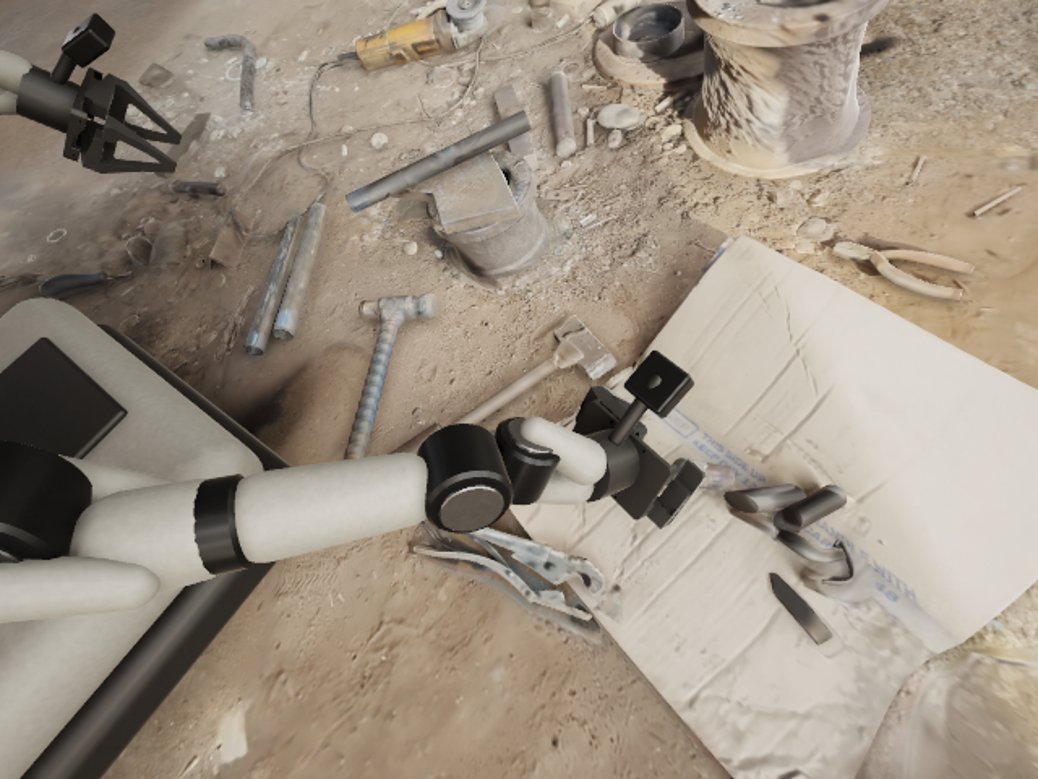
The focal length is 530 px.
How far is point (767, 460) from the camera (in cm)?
54.9
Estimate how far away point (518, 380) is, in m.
0.667
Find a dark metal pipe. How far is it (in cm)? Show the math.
Location: (508, 132)
Opposite edges: (348, 204), (528, 119)
Apparent size = √((528 − 348)² + (204 − 119)²) = 199 px
Physical size ≈ 27.7 cm
Depth = focal length × physical size ÷ apparent size = 530 × 27.7 ÷ 199 = 73.8 cm
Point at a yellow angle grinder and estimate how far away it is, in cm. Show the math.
Location: (432, 41)
Opposite edges: (361, 64), (482, 13)
Apparent size = √((482 − 361)² + (64 − 13)²) = 131 px
Physical size ≈ 28.1 cm
Depth = focal length × physical size ÷ apparent size = 530 × 28.1 ÷ 131 = 113.7 cm
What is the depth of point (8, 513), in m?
0.283
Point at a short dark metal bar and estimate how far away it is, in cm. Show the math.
Location: (790, 518)
Opposite edges: (777, 528), (843, 491)
Apparent size = √((843 − 777)² + (528 − 491)²) = 76 px
Physical size ≈ 6.9 cm
Depth = focal length × physical size ÷ apparent size = 530 × 6.9 ÷ 76 = 48.1 cm
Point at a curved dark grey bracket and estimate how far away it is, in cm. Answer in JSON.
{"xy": [823, 555], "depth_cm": 48.6}
